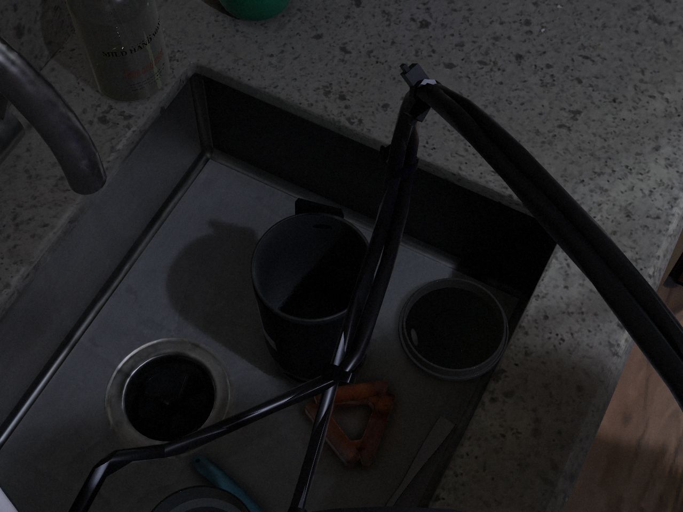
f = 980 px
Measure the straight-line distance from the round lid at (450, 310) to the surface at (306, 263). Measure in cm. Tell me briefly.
Around 16.6 centimeters, point to point.
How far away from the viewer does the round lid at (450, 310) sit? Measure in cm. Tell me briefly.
98.9 centimeters, roughly.
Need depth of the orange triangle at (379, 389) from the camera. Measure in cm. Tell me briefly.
About 93.6 centimeters from the camera.
